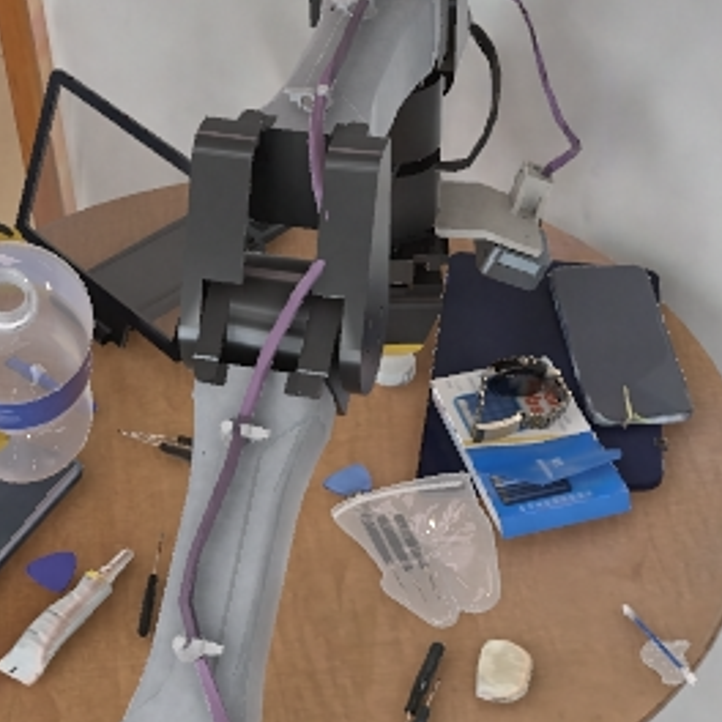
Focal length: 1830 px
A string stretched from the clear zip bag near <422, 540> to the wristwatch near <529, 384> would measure 5.2 inches.
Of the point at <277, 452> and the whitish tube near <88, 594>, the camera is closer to the point at <277, 452>.
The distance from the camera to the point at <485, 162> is 54.4 inches.
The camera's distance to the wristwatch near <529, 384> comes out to 45.8 inches.
